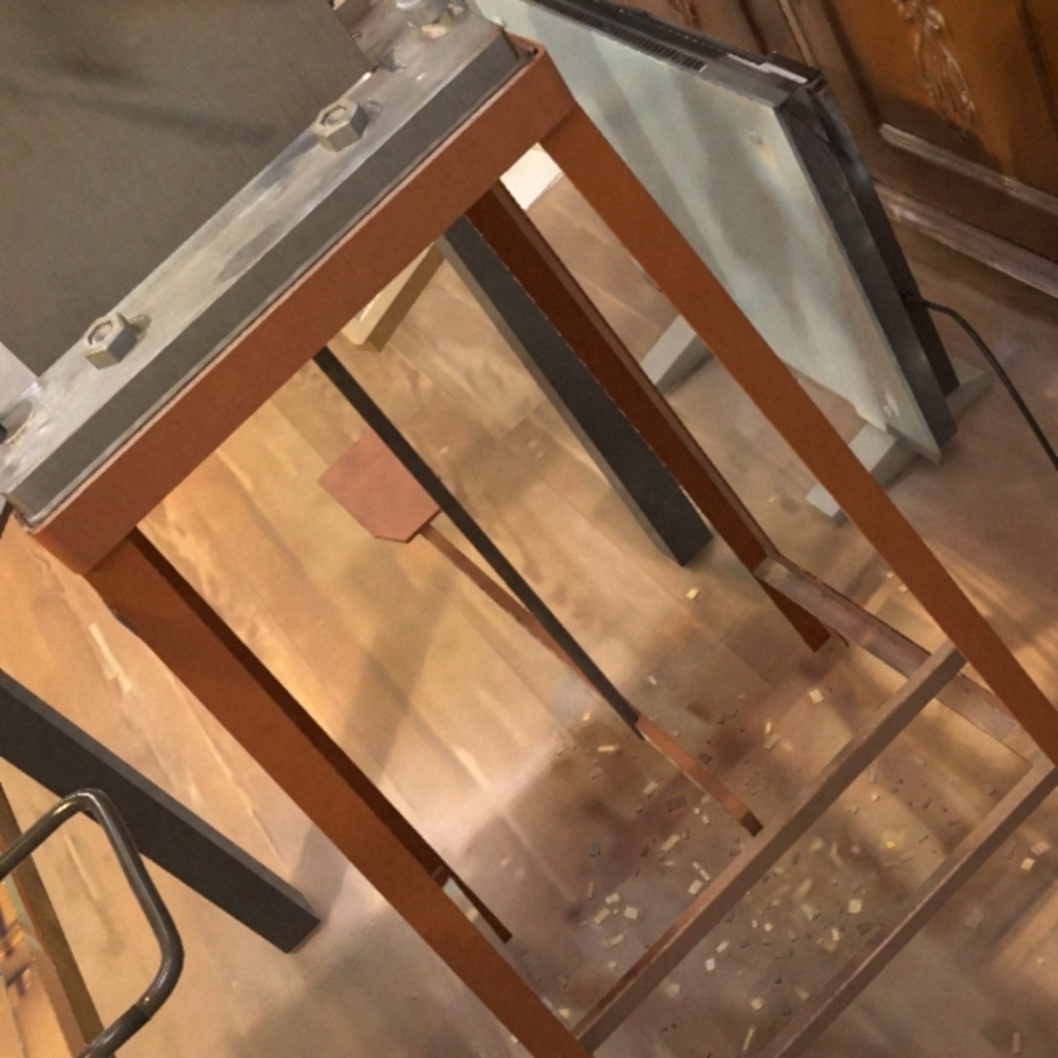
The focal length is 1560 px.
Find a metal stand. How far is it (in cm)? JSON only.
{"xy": [238, 185], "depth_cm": 78.5}
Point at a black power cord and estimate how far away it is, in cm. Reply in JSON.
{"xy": [966, 326], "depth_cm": 150.0}
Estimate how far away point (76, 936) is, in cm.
192.8
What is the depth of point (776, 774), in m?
1.59
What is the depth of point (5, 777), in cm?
217.8
